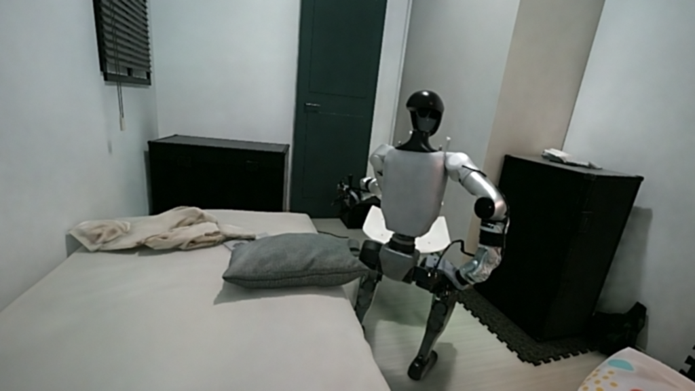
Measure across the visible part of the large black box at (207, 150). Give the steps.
Real size ≈ 89.0 cm
Edges: (147, 145), (288, 157)
Size in the image = √((288 − 147)² + (157 − 145)²) = 142 px
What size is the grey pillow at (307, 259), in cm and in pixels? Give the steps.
Real size ≈ 39.4 cm
Edges: (228, 263), (356, 258)
Size in the image = √((356 − 228)² + (263 − 258)²) = 128 px
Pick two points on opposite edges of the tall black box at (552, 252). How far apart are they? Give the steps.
Real size ≈ 86.5 cm
Edges: (532, 339), (574, 165)
Size in the image = √((574 − 532)² + (339 − 165)²) = 179 px
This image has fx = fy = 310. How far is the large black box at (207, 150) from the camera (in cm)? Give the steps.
Depth = focal length × real size ÷ size in the image = 310 × 89.0 ÷ 142 = 194.3 cm
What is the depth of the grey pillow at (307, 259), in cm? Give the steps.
Depth = focal length × real size ÷ size in the image = 310 × 39.4 ÷ 128 = 95.4 cm
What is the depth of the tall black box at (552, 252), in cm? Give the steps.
Depth = focal length × real size ÷ size in the image = 310 × 86.5 ÷ 179 = 149.8 cm
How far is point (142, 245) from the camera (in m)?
1.258
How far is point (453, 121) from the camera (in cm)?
201.4
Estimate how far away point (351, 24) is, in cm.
248.3
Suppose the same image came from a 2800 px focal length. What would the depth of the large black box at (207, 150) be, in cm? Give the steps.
Depth = focal length × real size ÷ size in the image = 2800 × 89.0 ÷ 142 = 1754.9 cm
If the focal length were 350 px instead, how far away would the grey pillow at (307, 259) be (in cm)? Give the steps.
Depth = focal length × real size ÷ size in the image = 350 × 39.4 ÷ 128 = 107.7 cm
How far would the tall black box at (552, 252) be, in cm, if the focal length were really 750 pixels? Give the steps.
Depth = focal length × real size ÷ size in the image = 750 × 86.5 ÷ 179 = 362.4 cm
